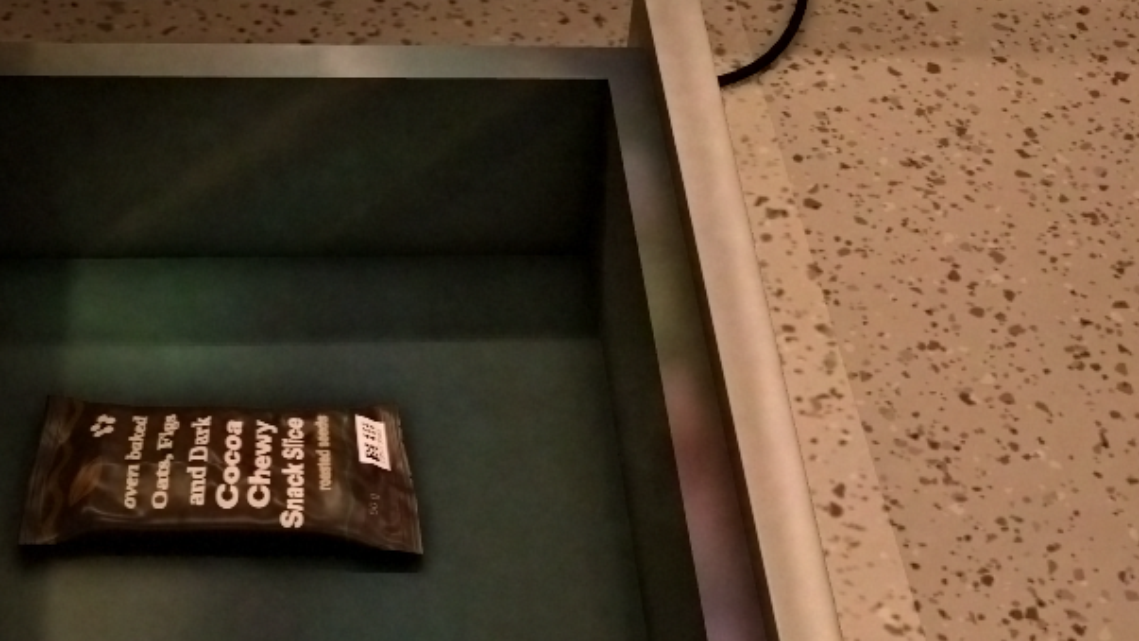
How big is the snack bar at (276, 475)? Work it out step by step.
Real span ≈ 12.6 cm
Edge pixels: (30, 470), (411, 479)
Span in the image = √((411 − 30)² + (479 − 470)²) = 381 px
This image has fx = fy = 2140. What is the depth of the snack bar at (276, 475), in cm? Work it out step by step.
Depth = focal length × real span ÷ span in the image = 2140 × 12.6 ÷ 381 = 70.8 cm
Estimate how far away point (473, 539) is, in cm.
72.0
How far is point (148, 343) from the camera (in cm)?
76.1
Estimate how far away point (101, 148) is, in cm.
74.6
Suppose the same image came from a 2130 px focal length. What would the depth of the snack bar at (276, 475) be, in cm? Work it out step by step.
Depth = focal length × real span ÷ span in the image = 2130 × 12.6 ÷ 381 = 70.4 cm
